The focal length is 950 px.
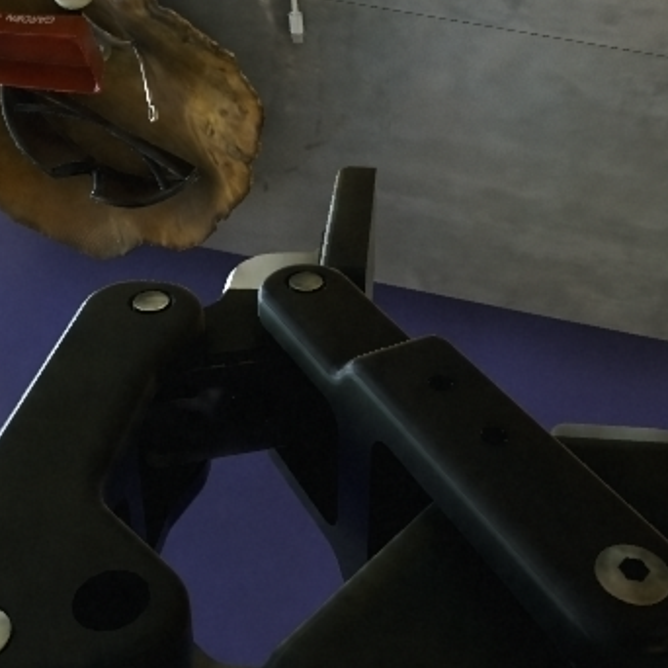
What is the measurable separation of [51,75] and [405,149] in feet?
0.71

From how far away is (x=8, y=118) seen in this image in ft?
1.94

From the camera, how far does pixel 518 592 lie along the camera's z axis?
7.9cm

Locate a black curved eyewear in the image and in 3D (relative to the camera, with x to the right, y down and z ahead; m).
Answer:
(41, 147), at (-0.186, -0.120, 0.608)

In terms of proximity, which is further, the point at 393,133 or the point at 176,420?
the point at 393,133

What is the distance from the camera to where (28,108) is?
590mm

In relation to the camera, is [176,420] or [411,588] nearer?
[411,588]

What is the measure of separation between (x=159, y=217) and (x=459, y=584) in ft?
1.88

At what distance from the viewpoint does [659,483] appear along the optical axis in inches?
3.63

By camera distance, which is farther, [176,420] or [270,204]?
[270,204]

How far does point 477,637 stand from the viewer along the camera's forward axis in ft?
0.26

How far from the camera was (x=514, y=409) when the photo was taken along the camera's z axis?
0.298 ft

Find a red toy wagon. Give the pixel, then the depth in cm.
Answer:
(41, 43), 54.7 cm

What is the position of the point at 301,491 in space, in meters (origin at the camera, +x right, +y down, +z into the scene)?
(-0.004, 0.019, 0.121)

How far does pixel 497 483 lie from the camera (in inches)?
3.24

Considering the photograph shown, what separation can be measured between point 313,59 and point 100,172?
0.528 feet

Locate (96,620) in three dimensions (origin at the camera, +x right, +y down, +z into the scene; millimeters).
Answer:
(-19, 23, 82)

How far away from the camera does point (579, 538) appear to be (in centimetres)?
7.7

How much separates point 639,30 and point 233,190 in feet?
0.83
